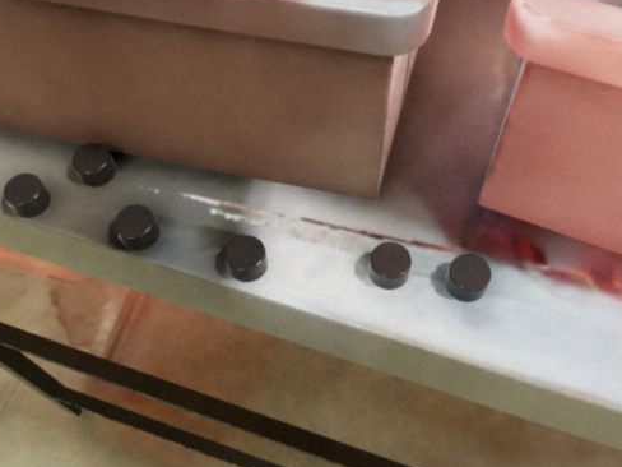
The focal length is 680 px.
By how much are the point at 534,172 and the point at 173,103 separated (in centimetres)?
14.4

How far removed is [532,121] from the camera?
0.240m

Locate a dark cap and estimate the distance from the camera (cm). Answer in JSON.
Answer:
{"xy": [388, 260], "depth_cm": 27.5}

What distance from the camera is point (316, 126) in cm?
26.3

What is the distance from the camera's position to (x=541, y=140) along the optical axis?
246 millimetres

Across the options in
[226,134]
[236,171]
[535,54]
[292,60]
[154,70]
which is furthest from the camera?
[236,171]

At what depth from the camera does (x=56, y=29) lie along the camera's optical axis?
0.250m

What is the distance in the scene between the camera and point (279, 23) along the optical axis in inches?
8.08

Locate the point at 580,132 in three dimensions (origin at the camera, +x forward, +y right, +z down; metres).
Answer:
(0.234, 0.092, -0.035)

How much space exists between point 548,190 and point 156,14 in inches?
6.35

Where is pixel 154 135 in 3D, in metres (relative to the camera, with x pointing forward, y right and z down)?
(0.296, -0.068, -0.043)

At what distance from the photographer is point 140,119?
28.7 centimetres

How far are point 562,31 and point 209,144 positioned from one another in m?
0.154

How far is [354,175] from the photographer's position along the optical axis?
0.939 ft

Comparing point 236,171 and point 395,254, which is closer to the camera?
point 395,254

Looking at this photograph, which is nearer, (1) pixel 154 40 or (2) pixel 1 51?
(1) pixel 154 40

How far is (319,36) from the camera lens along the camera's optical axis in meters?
0.206

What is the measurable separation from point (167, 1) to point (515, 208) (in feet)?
0.540
